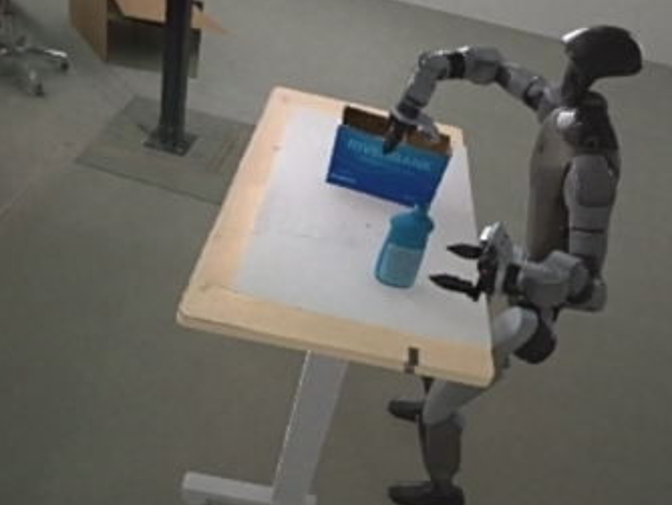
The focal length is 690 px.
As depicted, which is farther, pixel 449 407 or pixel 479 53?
pixel 449 407

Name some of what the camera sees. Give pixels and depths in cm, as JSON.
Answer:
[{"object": "blue detergent bottle", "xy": [403, 262], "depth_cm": 134.0}]

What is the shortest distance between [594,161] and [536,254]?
0.860ft

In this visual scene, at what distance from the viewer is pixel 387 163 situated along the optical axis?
60.08 inches

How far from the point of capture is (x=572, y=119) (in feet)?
4.185

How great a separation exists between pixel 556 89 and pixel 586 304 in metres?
0.473

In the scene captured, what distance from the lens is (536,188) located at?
4.323 feet

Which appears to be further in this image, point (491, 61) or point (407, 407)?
point (407, 407)

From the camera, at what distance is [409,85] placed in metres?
1.388

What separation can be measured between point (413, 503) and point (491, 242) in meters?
1.001

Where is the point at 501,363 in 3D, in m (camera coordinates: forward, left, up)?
(1.454, -0.349, -0.232)

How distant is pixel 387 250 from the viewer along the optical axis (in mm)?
1338

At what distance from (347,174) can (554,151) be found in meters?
0.486

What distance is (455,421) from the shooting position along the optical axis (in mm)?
1583

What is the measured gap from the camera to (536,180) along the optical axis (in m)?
1.318

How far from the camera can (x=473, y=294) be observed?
1105 millimetres

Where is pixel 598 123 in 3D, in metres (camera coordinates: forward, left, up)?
(1.240, -0.479, 0.234)

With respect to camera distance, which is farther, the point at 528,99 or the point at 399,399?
the point at 399,399
